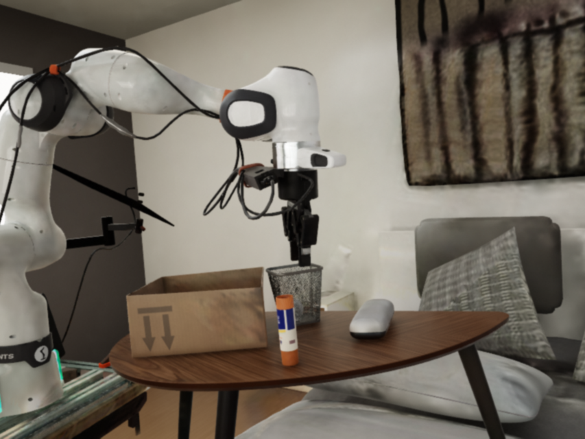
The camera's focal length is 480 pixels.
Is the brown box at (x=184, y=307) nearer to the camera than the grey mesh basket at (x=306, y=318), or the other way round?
The brown box
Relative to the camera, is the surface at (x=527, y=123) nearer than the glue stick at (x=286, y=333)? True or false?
False
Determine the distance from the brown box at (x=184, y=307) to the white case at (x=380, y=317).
33.4 cm
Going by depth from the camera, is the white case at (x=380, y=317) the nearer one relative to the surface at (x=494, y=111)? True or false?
True
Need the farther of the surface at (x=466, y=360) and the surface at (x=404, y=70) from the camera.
The surface at (x=404, y=70)
